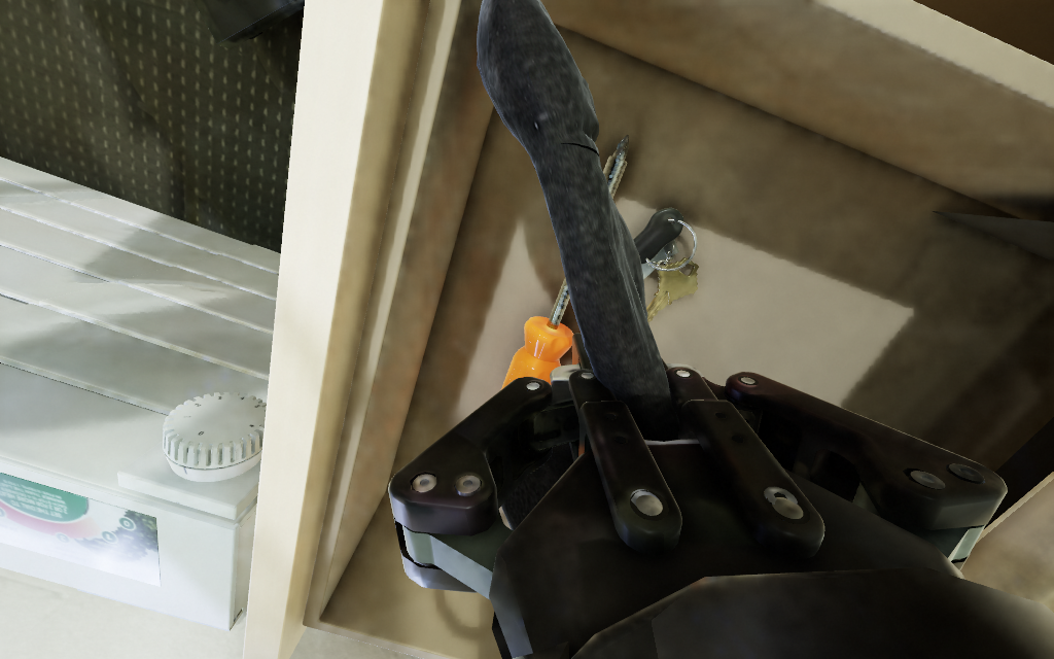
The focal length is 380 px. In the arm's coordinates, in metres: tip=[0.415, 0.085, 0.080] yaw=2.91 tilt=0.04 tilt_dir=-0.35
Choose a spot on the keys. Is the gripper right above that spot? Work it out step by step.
Keys: pixel (657, 230)
Spot straight below the gripper: (592, 307)
Error right in the image ~ 0.030 m
Error up in the image ~ 0.046 m
Image right, in the arm's axes = (cos(yaw), sin(yaw)) = (cos(2.91), sin(2.91)) = (-0.973, 0.230)
Image up, in the arm's axes = (-sin(yaw), cos(yaw)) = (-0.230, -0.973)
Move = error right * image right + error up * image up = 0.030 * (-0.973, 0.230) + 0.046 * (-0.230, -0.973) = (-0.040, -0.038) m
Goal = tip + move = (0.415, 0.085) + (-0.040, -0.038) = (0.375, 0.047) m
Length of the move = sqrt((-0.040)**2 + (-0.038)**2) = 0.055 m
Lined up (within 0.02 m)? 0.055 >= 0.02, so no
